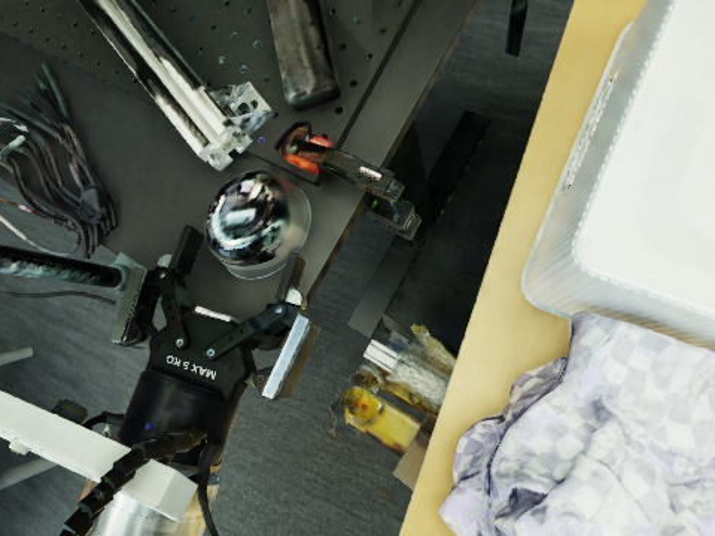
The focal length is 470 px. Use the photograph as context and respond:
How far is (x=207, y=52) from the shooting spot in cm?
42.9

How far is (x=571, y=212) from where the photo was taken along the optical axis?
1.115ft

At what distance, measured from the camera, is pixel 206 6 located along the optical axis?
1.432 ft

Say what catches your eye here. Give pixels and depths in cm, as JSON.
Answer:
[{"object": "shiny metallic cup", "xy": [279, 219], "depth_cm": 34.9}, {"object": "long black box", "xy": [312, 85], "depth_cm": 37.2}]

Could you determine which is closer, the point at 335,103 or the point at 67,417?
the point at 67,417

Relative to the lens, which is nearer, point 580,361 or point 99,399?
point 580,361

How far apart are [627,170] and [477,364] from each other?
219 mm

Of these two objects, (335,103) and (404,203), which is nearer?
(335,103)

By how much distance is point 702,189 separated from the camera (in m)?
0.29

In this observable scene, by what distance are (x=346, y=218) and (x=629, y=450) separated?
258mm

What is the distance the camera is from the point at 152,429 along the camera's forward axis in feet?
0.99

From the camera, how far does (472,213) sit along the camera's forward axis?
1.21 meters

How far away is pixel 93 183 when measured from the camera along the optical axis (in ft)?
1.43

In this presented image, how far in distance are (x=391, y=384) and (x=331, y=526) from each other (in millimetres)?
500

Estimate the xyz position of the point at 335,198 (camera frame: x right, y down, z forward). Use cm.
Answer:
(-1.9, -5.8, 39.7)

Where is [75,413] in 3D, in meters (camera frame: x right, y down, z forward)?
(-0.165, 0.085, 0.266)

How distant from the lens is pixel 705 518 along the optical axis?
1.018ft

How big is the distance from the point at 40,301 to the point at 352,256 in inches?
39.96
